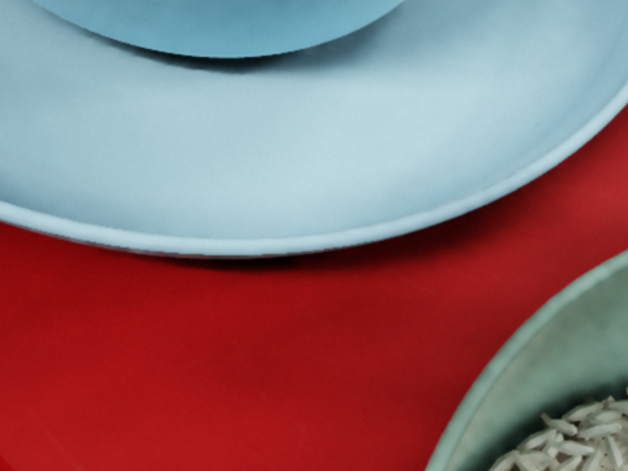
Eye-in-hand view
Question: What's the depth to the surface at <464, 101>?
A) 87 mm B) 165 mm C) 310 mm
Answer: B

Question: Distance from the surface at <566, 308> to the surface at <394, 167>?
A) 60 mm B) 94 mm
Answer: A

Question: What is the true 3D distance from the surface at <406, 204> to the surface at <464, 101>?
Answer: 26 mm

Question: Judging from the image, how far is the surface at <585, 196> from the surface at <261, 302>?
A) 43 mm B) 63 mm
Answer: B

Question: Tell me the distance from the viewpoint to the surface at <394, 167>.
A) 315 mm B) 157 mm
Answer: B

